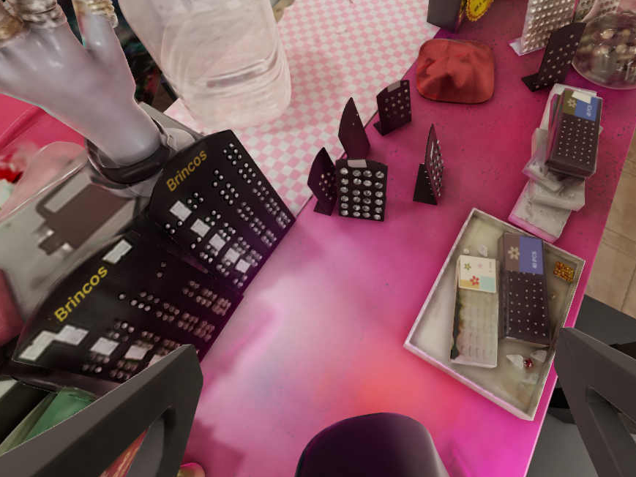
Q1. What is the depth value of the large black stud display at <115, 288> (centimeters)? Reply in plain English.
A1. 31.5 centimetres.

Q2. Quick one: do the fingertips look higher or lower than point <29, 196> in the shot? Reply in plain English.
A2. In the shot, the fingertips appear lower than point <29, 196>.

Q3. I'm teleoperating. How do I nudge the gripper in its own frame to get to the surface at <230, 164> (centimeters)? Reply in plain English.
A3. Using the gripper's own axes, the move from the fingertips to the surface at <230, 164> is 13.7 centimetres to the left, 3.5 centimetres down and 28.6 centimetres forward.

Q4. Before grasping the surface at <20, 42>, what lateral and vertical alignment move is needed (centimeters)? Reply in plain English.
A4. Slide 20.8 centimetres to the left and 8.0 centimetres up.

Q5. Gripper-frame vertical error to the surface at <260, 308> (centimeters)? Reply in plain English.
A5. The TCP, moving up or down in the gripper frame to center on the surface at <260, 308>, needs to go 21.5 centimetres down.

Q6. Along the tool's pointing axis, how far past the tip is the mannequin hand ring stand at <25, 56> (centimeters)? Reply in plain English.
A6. 17.1 centimetres along the approach axis.

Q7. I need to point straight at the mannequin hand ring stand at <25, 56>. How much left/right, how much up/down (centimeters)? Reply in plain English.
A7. Move the gripper 21.3 centimetres to the left and 7.2 centimetres up.

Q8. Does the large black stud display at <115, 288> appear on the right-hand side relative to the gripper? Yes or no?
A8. no

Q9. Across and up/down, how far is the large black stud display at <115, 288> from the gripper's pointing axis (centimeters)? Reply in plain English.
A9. The in-plane displacement from the gripper axis to the large black stud display at <115, 288> amounts to 21.0 centimetres to the left and 11.1 centimetres down.

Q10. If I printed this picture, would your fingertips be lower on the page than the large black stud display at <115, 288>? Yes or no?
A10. Yes.

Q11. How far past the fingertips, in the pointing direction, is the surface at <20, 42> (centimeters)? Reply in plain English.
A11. I'd say 16.4 centimetres.

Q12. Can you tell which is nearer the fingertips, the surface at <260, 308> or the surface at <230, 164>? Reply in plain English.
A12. Pretty sure it's the surface at <230, 164>.

